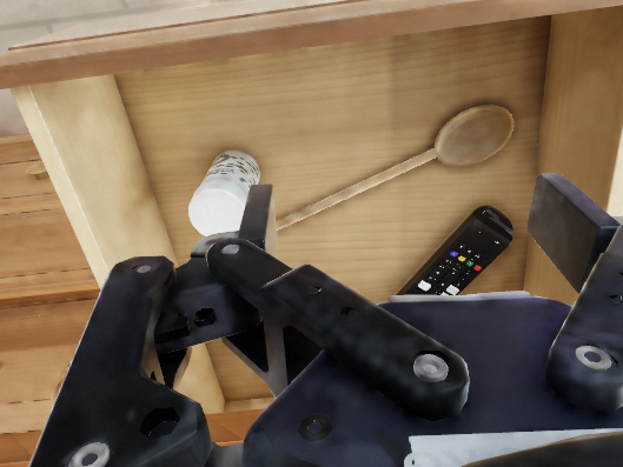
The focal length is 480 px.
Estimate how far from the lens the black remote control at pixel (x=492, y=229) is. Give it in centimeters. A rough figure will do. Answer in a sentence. In this image, the depth of the black remote control at pixel (x=492, y=229) is roughly 40 cm.
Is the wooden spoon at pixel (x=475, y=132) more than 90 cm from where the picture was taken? Nope
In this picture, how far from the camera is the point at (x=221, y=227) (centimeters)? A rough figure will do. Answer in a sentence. The distance between the lens and the point at (x=221, y=227) is 34 cm.
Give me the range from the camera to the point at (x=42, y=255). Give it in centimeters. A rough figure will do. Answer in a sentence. The estimated depth of the point at (x=42, y=255) from the camera is 58 cm.
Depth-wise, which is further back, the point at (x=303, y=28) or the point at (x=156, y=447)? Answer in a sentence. Checking the point at (x=303, y=28) against the point at (x=156, y=447), the farther from the camera turns out to be the point at (x=303, y=28).
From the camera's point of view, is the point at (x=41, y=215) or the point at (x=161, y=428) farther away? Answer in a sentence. Between the point at (x=161, y=428) and the point at (x=41, y=215), the object deeper in the scene is the point at (x=41, y=215).
